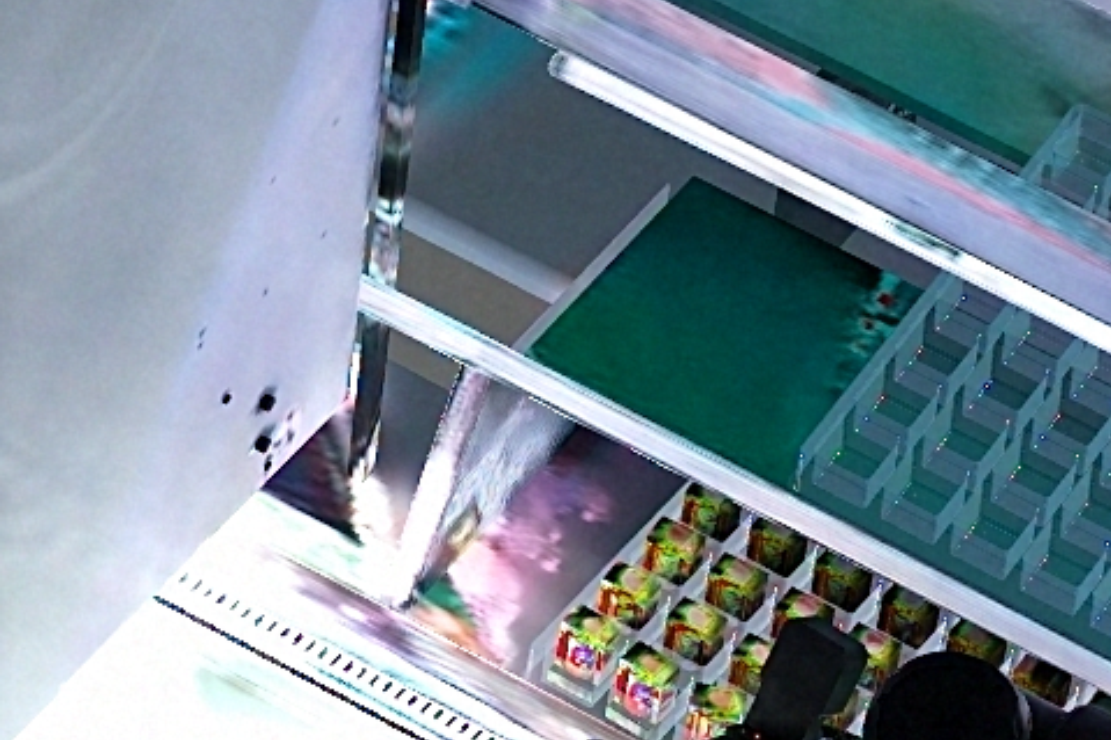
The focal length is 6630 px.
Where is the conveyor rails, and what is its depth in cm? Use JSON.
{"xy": [400, 648], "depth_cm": 413.4}
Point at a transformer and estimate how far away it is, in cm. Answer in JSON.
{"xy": [743, 585], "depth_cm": 413.7}
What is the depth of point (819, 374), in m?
4.098
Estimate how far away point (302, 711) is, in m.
4.184
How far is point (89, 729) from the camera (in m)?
4.153
